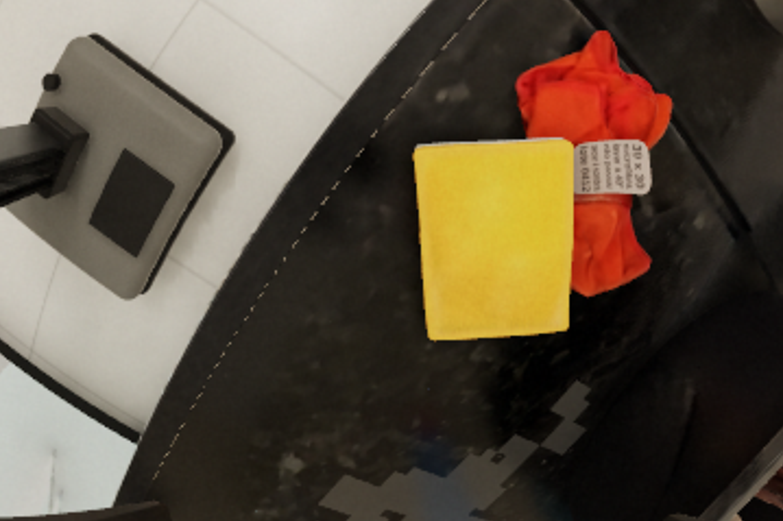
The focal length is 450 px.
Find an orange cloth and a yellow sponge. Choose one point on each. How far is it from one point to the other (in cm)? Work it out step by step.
Orange cloth: at (624, 118), depth ≈ 21.5 cm
Yellow sponge: at (485, 273), depth ≈ 22.7 cm
Offset in the image plane ≈ 11.0 cm
Depth offset = 22.7 - 21.5 = 1.2 cm
Total distance = √(offset in the image plane² + depth offset²) = √(11.0² + 1.2²) = 11.1 cm
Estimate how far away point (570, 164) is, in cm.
20.9
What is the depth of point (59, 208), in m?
0.753
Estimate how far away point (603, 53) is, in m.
0.220
